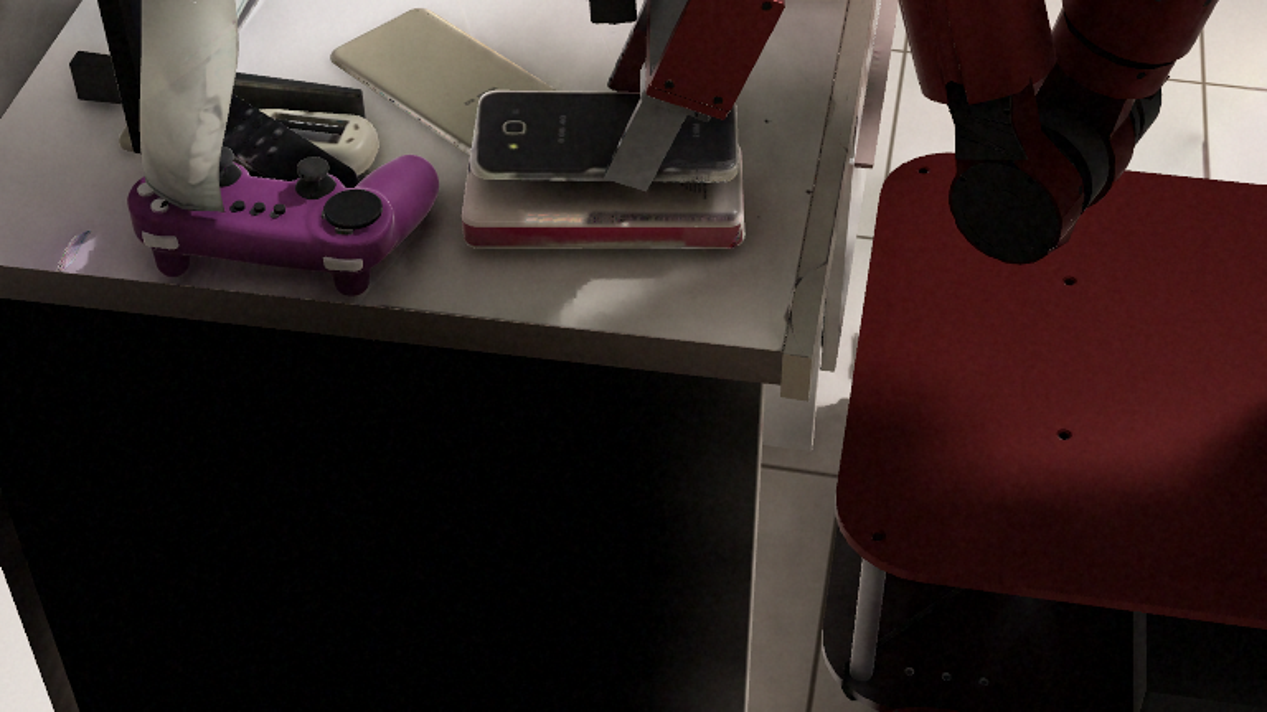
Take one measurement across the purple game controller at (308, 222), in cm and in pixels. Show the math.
Real size ≈ 15.0 cm
Edges: (130, 214), (417, 227)
Apparent size = √((417 − 130)² + (227 − 214)²) = 287 px
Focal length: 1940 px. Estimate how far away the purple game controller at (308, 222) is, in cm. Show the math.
Depth = focal length × real size / apparent size = 1940 × 15.0 / 287 = 101.4 cm
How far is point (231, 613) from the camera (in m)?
1.26
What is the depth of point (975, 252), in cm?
178.6
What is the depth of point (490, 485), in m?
1.13
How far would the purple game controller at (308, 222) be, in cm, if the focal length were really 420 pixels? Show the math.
Depth = focal length × real size / apparent size = 420 × 15.0 / 287 = 22.0 cm
